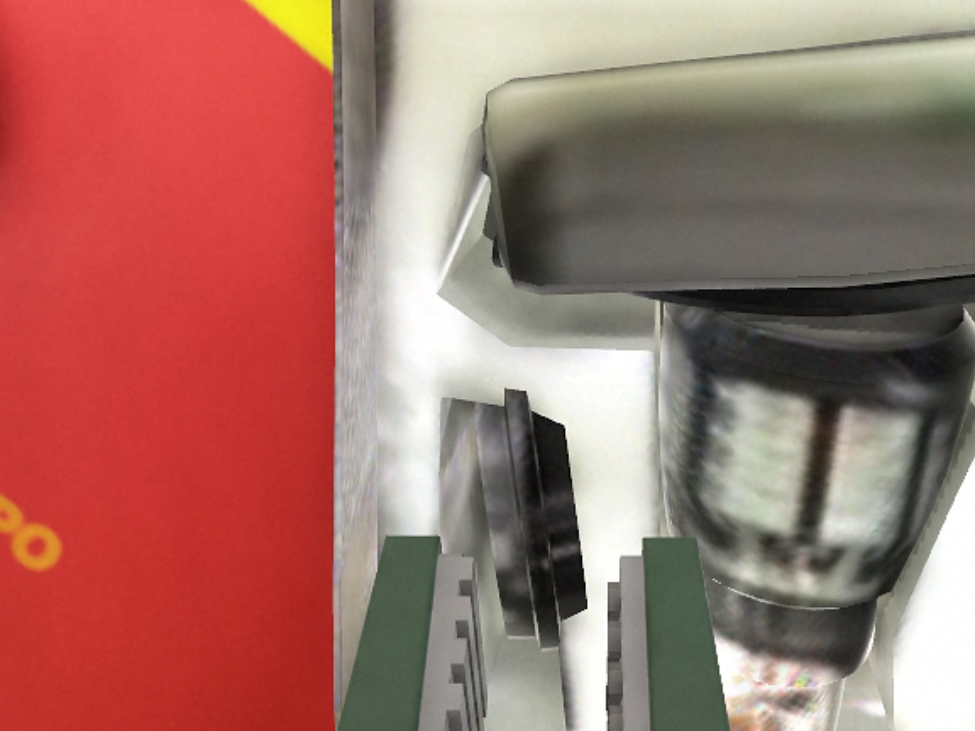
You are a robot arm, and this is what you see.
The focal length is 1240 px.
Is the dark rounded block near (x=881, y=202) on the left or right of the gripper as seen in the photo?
Right.
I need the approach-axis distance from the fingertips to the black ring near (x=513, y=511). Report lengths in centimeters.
2.5 cm.
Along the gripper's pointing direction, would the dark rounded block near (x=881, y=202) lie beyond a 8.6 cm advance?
No.
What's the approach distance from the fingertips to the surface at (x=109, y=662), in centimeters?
5.1 cm.
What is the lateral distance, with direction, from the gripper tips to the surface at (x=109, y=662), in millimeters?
Left: 74 mm.
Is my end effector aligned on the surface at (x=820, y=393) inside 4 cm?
Yes.
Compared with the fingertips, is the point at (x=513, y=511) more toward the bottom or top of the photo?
Top.
